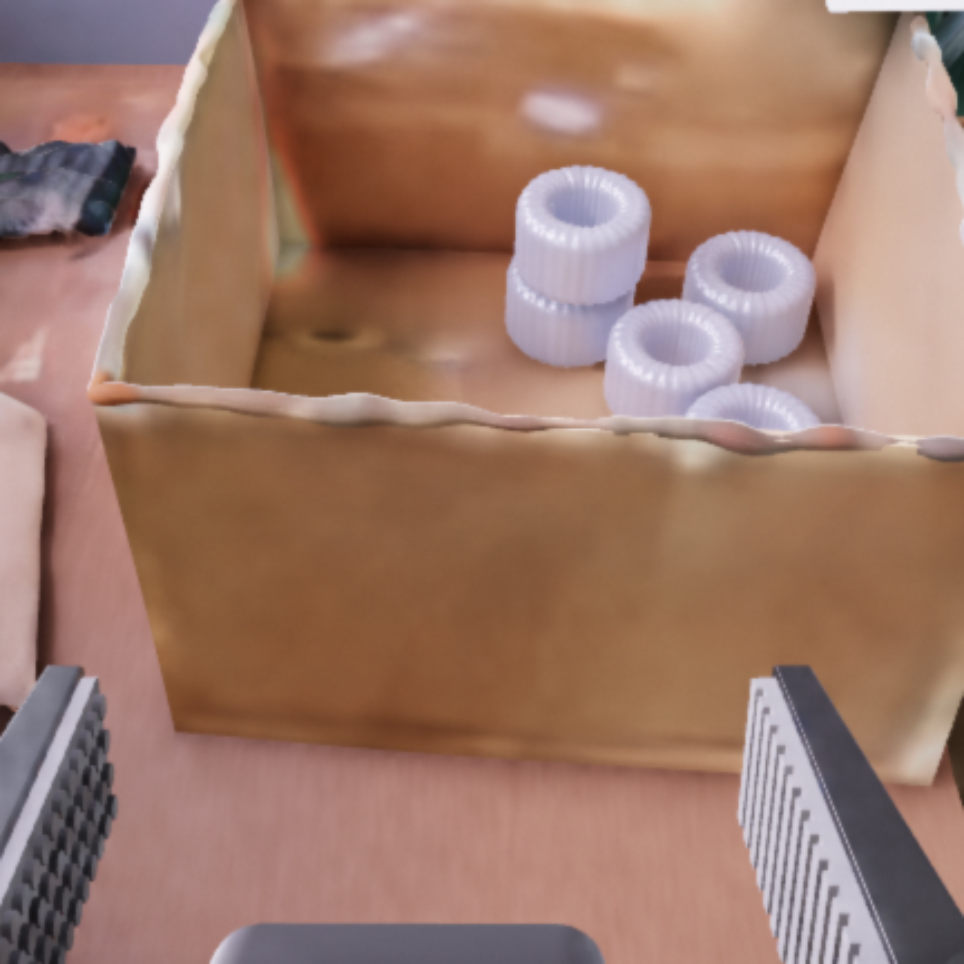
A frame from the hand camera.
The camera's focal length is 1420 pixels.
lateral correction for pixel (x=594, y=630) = right
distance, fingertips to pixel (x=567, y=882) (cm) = 37
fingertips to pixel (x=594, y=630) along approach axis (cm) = 28
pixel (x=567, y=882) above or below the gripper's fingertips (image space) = below
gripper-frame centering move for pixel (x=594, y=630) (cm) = right 6; down 15
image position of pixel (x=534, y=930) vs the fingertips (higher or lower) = lower
